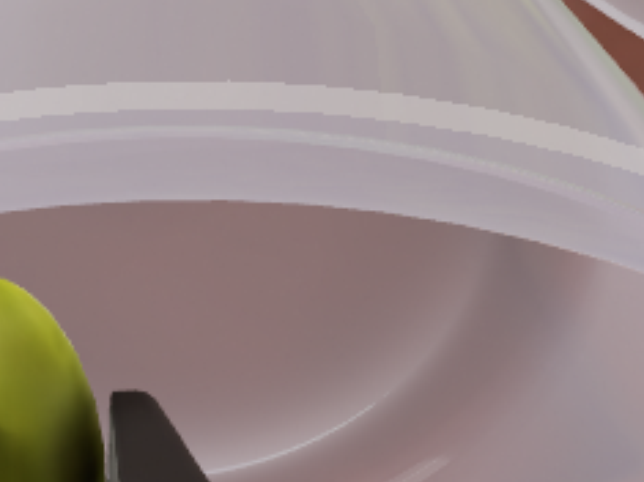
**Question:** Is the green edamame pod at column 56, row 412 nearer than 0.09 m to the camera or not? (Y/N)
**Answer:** N

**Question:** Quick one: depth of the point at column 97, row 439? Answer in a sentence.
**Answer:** I'd estimate 0.134 m.

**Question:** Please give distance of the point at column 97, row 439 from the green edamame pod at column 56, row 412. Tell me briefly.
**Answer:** ~0.006 m

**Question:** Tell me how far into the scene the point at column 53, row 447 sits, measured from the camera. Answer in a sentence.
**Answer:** That's 0.132 m.

